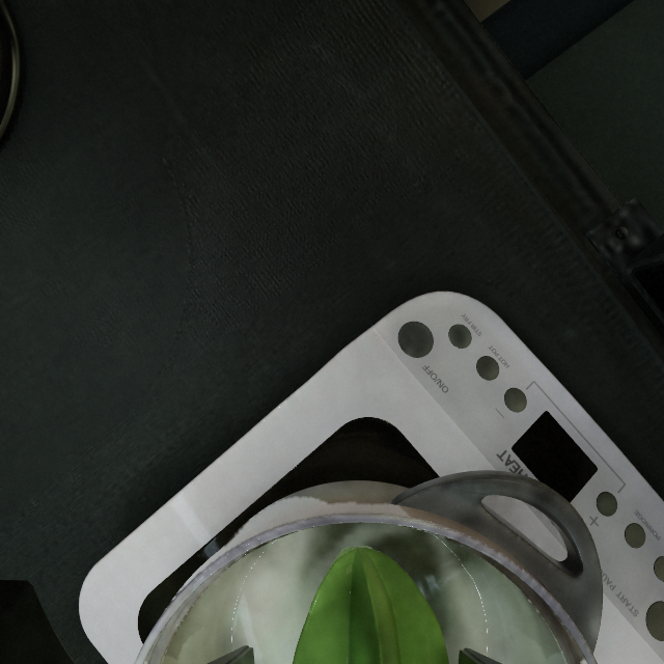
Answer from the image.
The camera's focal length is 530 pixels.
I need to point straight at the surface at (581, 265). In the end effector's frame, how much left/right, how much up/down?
Right by 9.1 centimetres, up by 8.8 centimetres.
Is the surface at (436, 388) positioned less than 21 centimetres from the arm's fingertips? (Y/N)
Y.
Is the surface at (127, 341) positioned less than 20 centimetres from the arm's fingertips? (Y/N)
Y.
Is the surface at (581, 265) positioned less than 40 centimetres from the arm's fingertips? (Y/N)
Y.
